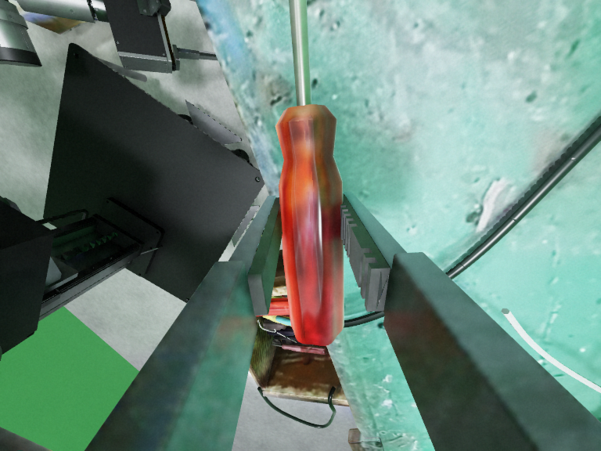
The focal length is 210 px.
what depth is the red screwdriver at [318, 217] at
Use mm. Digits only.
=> 72
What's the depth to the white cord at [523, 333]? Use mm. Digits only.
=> 104
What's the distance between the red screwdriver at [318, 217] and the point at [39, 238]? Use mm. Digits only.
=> 289
